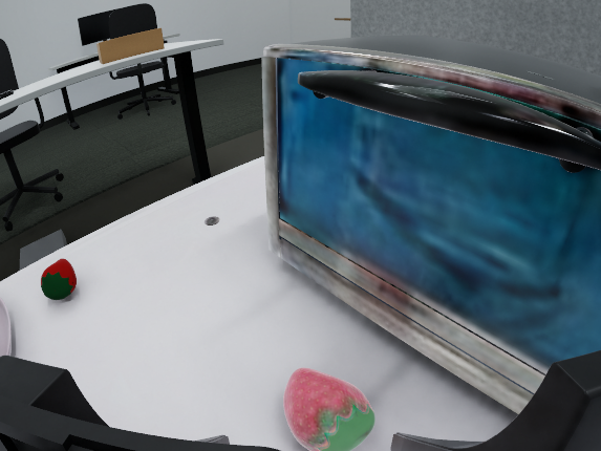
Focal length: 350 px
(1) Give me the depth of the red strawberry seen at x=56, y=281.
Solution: Approximately 29.5 centimetres
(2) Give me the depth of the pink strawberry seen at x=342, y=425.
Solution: Approximately 17.0 centimetres
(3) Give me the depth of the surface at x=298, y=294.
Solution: Approximately 31.5 centimetres
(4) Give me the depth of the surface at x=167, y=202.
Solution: Approximately 46.8 centimetres
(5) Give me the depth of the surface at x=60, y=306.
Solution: Approximately 30.5 centimetres
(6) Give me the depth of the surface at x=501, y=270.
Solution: Approximately 16.6 centimetres
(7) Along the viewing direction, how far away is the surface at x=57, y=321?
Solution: Approximately 28.8 centimetres
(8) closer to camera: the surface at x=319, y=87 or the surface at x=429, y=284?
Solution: The surface at x=319, y=87
